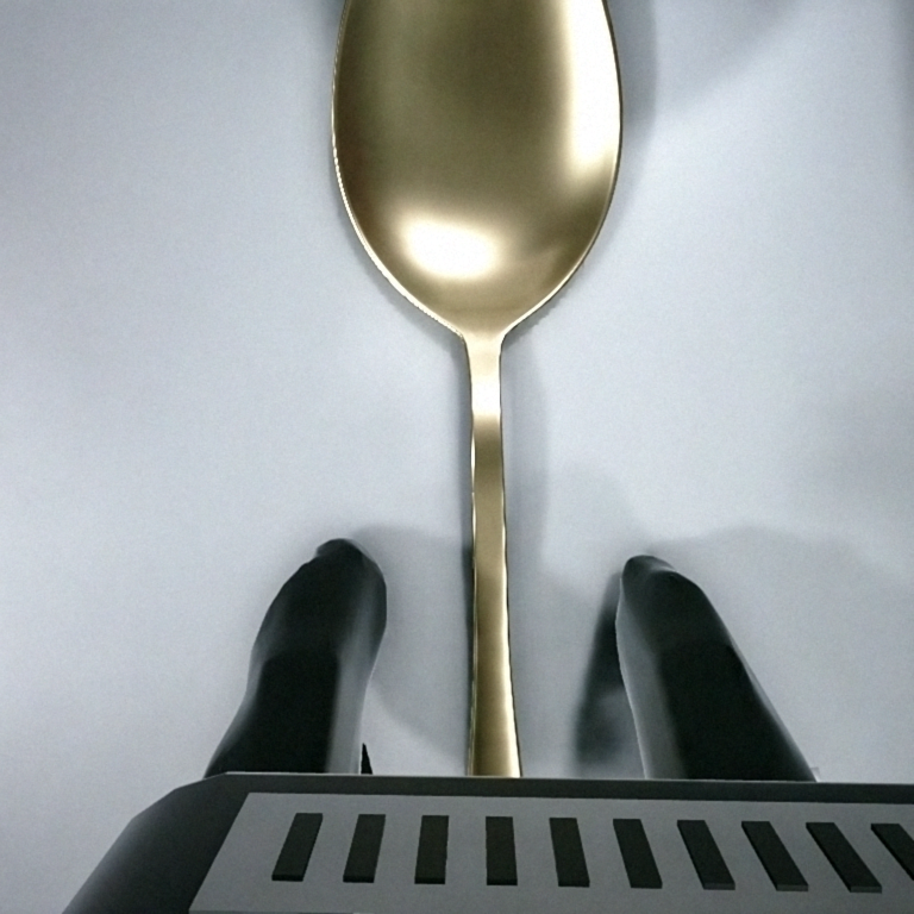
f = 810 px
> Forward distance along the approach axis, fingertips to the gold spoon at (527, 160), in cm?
4.1 cm
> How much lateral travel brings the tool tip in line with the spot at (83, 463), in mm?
left 68 mm
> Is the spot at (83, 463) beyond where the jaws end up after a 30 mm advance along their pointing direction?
no
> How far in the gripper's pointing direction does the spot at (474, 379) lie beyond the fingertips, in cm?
1.4 cm
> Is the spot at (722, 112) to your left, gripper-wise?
no
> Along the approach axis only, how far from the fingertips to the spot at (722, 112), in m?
0.048 m
